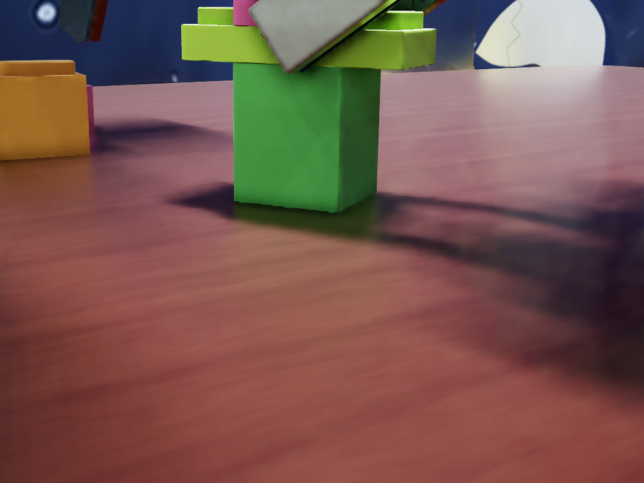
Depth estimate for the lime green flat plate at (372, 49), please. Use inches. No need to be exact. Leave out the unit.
9
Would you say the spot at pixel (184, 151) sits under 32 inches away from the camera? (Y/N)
Y
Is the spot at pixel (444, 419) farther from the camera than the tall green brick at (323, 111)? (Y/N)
N
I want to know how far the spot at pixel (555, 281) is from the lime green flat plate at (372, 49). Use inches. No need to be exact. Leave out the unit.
3
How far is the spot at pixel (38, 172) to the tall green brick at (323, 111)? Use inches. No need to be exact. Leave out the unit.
4
